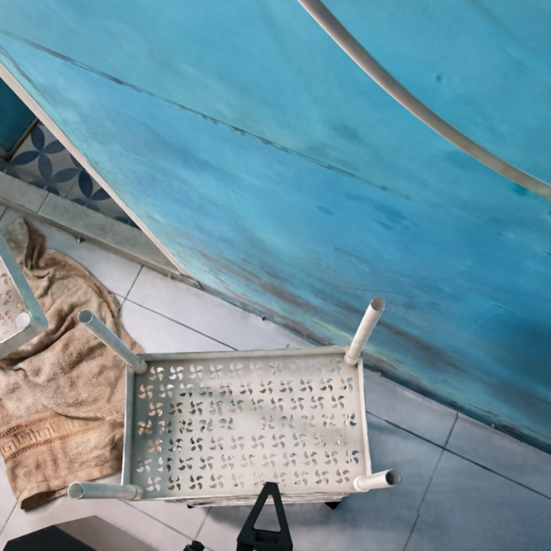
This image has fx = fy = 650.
(1) How far into the scene is the white perforated shelf near (30,326), counting from the camera, in mm?
Solution: 814 millimeters
(2) How far into the scene is the spot at (66,376), counting from the camera, in mm?
Solution: 1467 millimeters
(3) How far into the scene is the white pole near (379,480), counting from the camera, in mm?
Solution: 638 millimeters
(4) How far into the scene is the spot at (156,66), counting from the camera, in mm?
Solution: 482 millimeters
(5) How far into the scene is the spot at (506,111), counting from the camera, in mm?
Solution: 335 millimeters
(6) How far into the scene is the spot at (280,385), counting from the camera, in mm?
Solution: 894 millimeters
